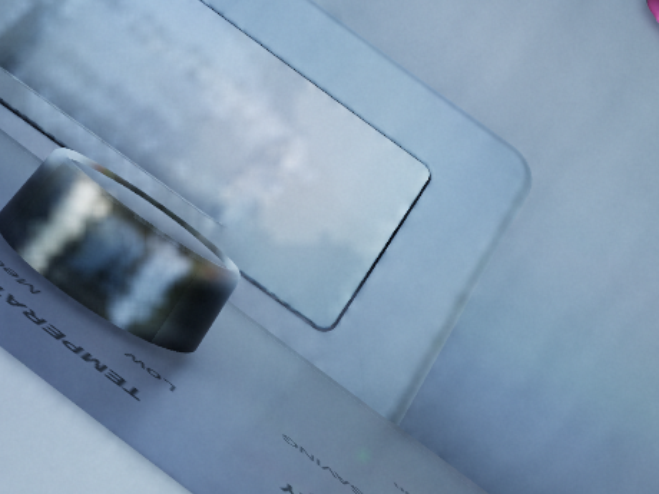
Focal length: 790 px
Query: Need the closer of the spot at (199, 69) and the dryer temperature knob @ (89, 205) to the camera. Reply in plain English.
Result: It's the dryer temperature knob @ (89, 205).
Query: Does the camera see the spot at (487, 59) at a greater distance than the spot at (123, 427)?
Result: yep
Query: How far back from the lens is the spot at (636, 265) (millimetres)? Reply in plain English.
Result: I'd say 361 millimetres.
